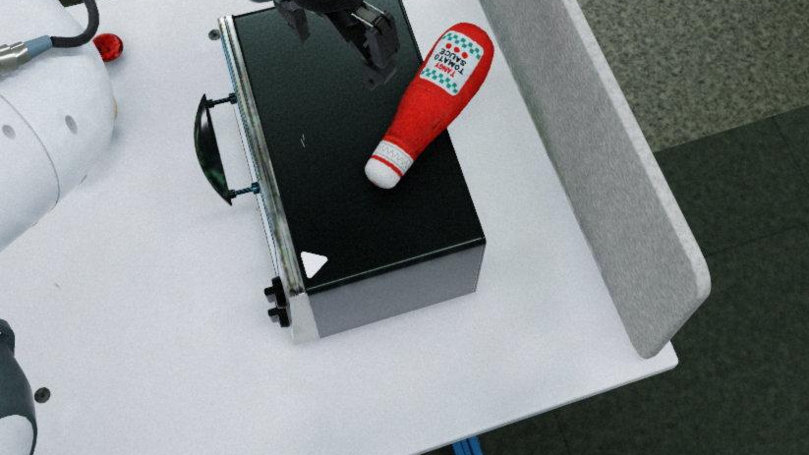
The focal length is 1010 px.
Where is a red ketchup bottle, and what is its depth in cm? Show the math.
Location: (462, 53)
Opposite edges: (377, 185), (481, 29)
Apparent span = √((481 - 377)² + (185 - 29)²) = 187 px
Real span ≈ 21.8 cm
Distance = focal length · real span / apparent span = 1010 · 21.8 / 187 = 117.7 cm
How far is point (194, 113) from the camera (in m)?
1.424
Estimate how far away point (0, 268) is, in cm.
131.1
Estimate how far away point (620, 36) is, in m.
2.200
